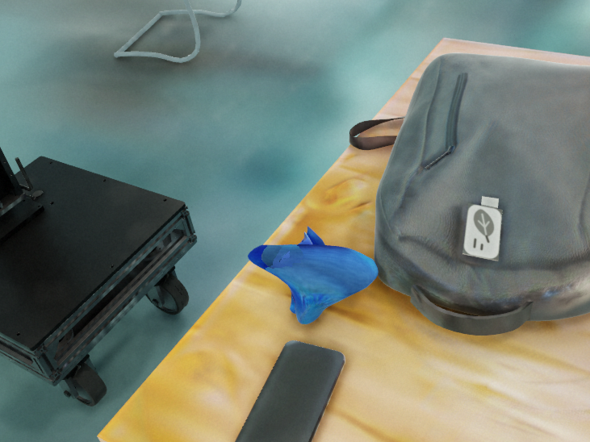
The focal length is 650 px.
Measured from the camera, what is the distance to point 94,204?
169.5 cm

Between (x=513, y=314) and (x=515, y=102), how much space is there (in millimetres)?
288

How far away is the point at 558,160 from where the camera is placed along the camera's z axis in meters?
0.777

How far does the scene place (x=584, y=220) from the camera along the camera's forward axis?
0.736 m

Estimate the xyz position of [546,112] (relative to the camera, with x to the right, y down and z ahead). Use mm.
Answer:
(319, -138, 821)

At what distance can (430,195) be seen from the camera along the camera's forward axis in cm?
78.0

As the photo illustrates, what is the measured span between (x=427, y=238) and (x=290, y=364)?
0.712ft

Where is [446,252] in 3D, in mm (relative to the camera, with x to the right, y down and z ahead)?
(178, 36, 759)

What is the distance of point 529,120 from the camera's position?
0.811 metres

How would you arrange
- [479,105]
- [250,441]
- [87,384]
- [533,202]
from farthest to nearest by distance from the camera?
[87,384]
[479,105]
[533,202]
[250,441]

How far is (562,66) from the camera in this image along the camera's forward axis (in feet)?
2.978

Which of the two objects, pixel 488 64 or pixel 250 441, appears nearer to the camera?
pixel 250 441

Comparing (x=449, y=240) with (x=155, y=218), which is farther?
(x=155, y=218)

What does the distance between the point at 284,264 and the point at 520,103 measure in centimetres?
36.9

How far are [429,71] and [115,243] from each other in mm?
914

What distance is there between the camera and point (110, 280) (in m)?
1.488

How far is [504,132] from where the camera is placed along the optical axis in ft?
2.628
